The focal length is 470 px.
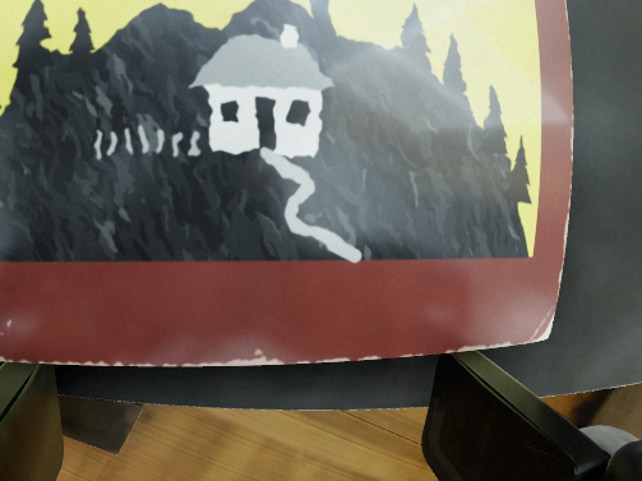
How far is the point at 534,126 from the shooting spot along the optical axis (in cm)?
7.3

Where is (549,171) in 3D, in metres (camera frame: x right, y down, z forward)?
(0.040, -0.012, 0.075)

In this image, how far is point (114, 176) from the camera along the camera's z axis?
0.056 m

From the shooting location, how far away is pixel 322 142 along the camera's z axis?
0.063m

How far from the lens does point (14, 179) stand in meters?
0.052

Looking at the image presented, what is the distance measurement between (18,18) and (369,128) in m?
0.051

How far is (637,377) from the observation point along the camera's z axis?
119 millimetres

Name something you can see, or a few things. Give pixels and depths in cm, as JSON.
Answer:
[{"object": "book", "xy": [289, 21], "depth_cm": 5.9}]

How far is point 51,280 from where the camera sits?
0.056 metres

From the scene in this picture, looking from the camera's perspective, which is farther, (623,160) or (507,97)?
(623,160)

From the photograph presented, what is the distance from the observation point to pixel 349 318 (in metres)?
0.069

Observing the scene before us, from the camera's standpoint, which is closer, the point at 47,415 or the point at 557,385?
the point at 47,415

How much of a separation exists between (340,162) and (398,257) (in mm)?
16

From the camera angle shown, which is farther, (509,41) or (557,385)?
(557,385)

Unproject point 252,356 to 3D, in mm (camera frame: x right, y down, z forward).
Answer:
(-10, 17, 66)

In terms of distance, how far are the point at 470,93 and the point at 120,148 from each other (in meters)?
0.052

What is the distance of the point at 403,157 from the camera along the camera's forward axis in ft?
0.219
